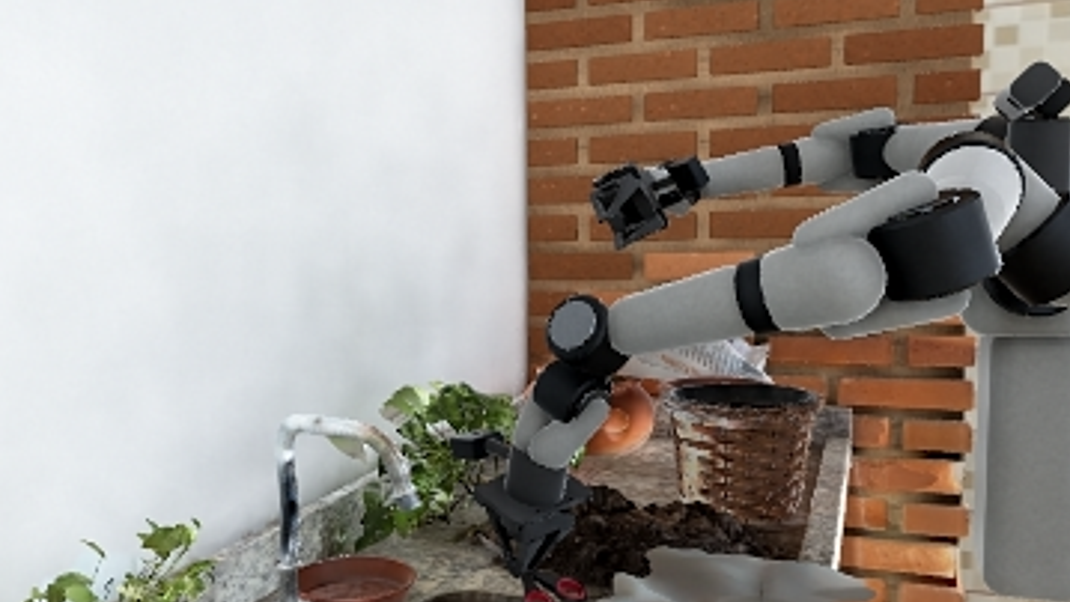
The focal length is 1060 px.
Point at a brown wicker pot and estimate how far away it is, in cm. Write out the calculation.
Pixel: (758, 445)
Endpoints: (674, 454), (806, 454)
Apparent size = 806 - 674 = 132 px
True size ≈ 16.8 cm
Depth = focal length · true size / apparent size = 1060 · 16.8 / 132 = 134.9 cm
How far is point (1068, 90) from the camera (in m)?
1.084
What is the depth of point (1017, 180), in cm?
91.6
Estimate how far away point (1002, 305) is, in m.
1.062
